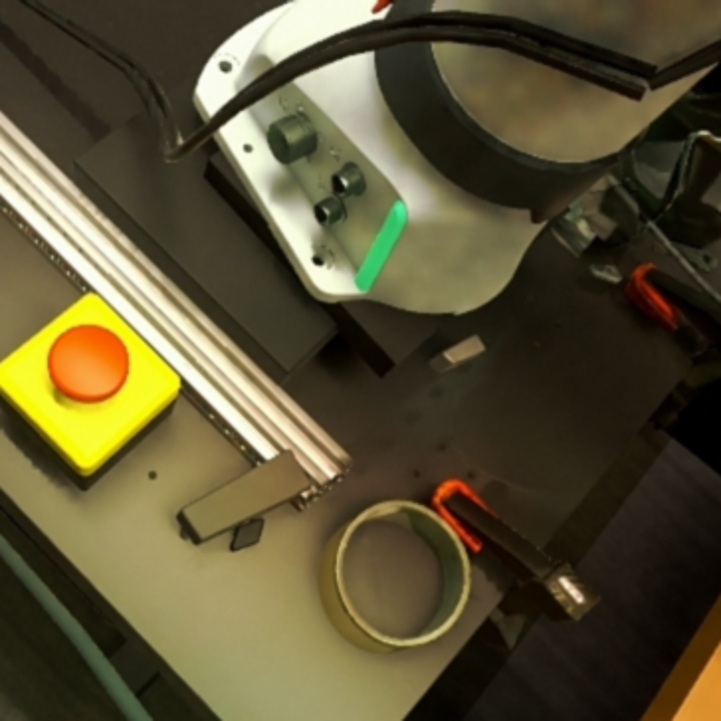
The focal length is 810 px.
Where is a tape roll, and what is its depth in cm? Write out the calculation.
Pixel: (452, 545)
Opposite edges: (339, 633), (447, 525)
Apparent size = sqrt((447 - 339)**2 + (633 - 525)**2) = 153 px
Real size ~ 9.0 cm
Depth = focal length * real size / apparent size = 810 * 9.0 / 153 = 47.6 cm
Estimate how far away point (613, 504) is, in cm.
149.3
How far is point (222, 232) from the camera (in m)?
0.482
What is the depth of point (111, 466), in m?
0.463
